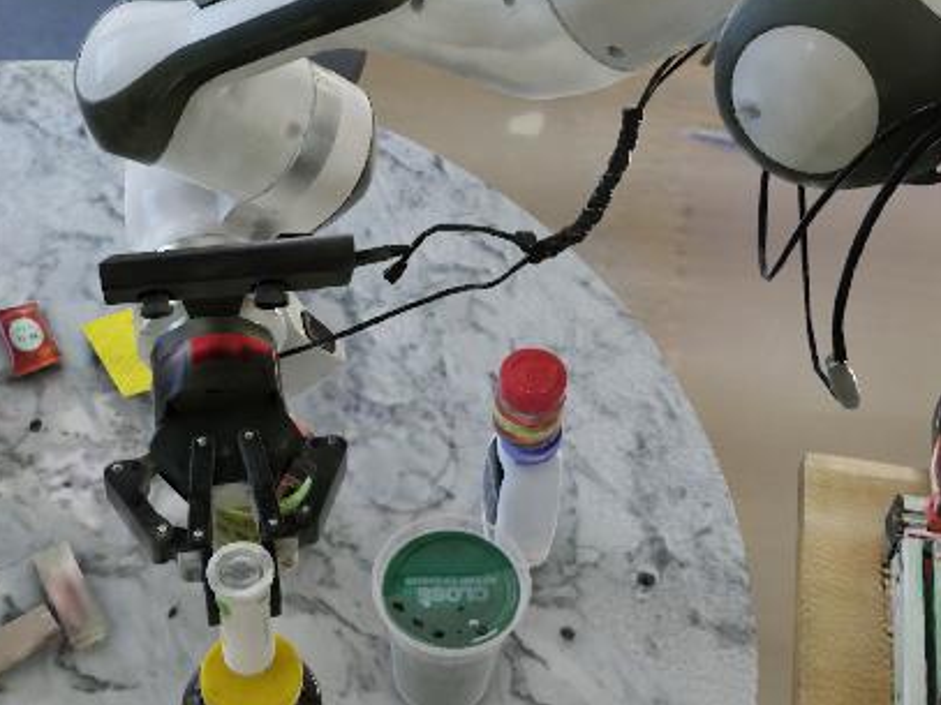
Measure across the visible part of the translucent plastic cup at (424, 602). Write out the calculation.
True size ≈ 9.2 cm
Endpoints: (372, 575), (503, 642)
Size in the image = √((503 - 372)² + (642 - 575)²) = 147 px
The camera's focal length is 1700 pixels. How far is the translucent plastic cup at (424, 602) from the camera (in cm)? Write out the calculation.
Distance = focal length · true size / size in the image = 1700 · 9.2 / 147 = 106.4 cm
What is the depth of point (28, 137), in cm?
141.5
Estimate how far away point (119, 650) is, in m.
1.129
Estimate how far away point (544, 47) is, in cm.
85.0
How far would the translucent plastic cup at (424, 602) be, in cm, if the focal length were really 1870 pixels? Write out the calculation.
Distance = focal length · true size / size in the image = 1870 · 9.2 / 147 = 117.0 cm
